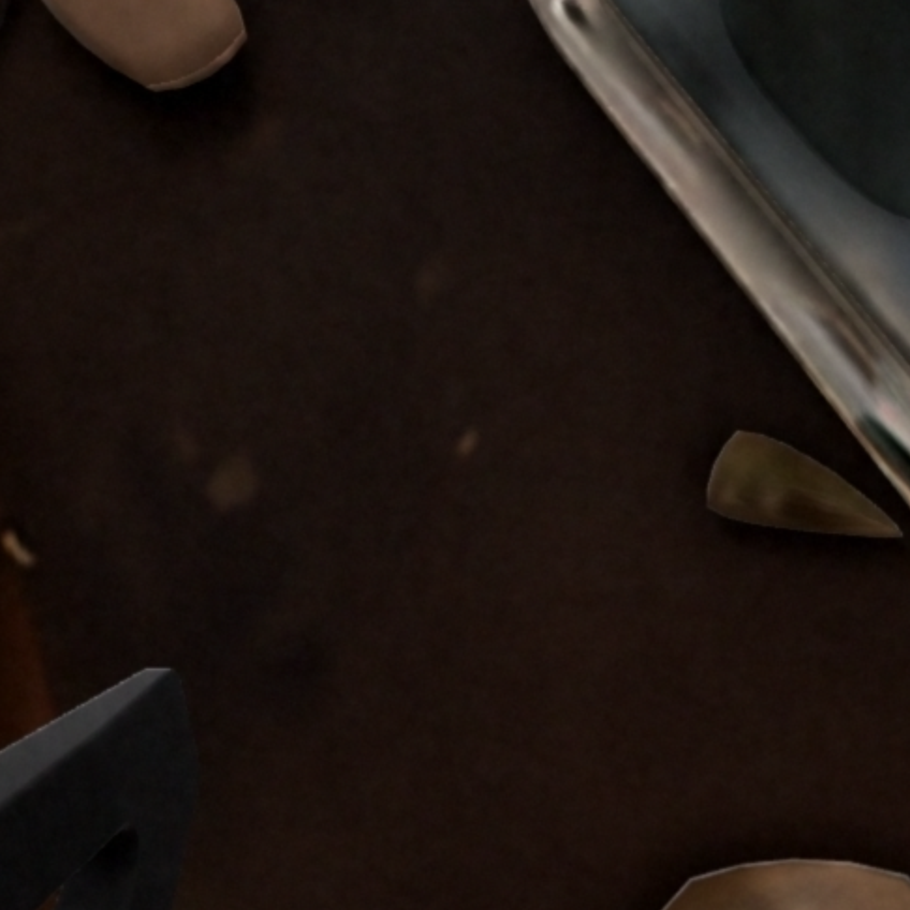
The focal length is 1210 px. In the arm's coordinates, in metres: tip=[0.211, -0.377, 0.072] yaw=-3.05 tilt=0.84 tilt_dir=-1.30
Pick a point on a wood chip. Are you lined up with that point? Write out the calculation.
Wood chip: pixel (794, 485)
Where the gripper would land if lowered vertically: (722, 780)
Offset right in the picture: about 0.016 m
Offset up in the picture: about 0.052 m
Picture right, in the arm's axes = (cos(yaw), sin(yaw)) = (cos(-3.05), sin(-3.05)) = (-0.996, -0.091)
Picture up, in the arm's axes = (-sin(yaw), cos(yaw)) = (0.091, -0.996)
Move = offset right * picture right + offset up * picture up = 0.016 * (-0.996, -0.091) + 0.052 * (0.091, -0.996) = (-0.011, -0.053) m
Goal = tip + move = (0.211, -0.377) + (-0.011, -0.053) = (0.200, -0.430) m
Length of the move = sqrt((-0.011)^2 + (-0.053)^2) = 0.054 m
Lined up (within 0.02 m)? 0.054 >= 0.02, so no
